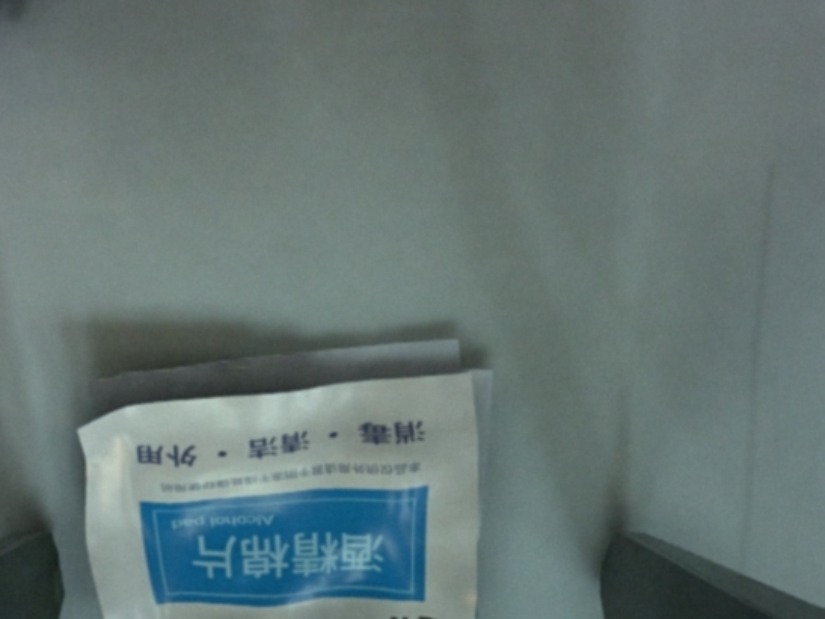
- tool tip to the spot at 677,14 along axis (millimetres): 26
- end effector tip to the spot at 85,26 distance (millimetres): 68
- lateral gap from the jaws to the spot at 677,14 (millimetres): right: 39
